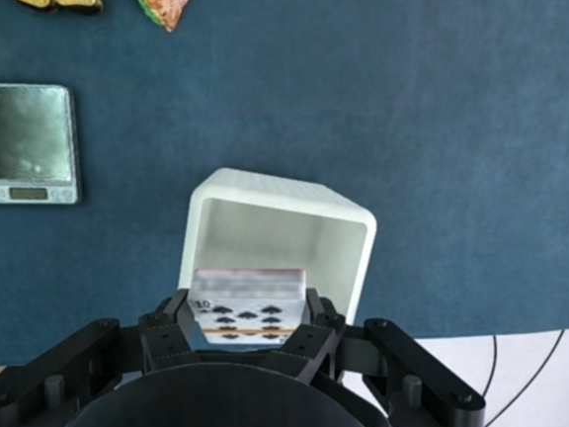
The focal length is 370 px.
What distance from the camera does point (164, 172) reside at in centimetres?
42.7

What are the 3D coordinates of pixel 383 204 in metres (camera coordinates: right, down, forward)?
(0.121, -0.011, 0.466)

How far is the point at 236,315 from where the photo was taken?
7.77 inches

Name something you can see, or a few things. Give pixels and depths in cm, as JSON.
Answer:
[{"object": "digital scale", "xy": [7, 130], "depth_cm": 38.2}]

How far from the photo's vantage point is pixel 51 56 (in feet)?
1.277

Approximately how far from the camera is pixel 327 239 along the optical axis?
41.7cm

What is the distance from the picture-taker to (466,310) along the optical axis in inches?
20.09

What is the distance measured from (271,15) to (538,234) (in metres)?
0.430

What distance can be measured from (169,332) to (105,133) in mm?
353

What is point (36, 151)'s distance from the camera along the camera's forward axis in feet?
1.276

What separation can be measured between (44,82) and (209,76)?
6.98 inches

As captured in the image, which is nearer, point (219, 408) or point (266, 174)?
point (219, 408)

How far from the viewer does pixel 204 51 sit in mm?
407

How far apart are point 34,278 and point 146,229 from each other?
0.487 ft

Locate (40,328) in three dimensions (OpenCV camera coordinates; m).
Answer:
(-0.304, 0.143, 0.446)

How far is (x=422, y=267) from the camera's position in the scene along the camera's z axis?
0.490 meters

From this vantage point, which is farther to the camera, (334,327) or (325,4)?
(325,4)

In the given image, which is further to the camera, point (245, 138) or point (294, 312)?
point (245, 138)
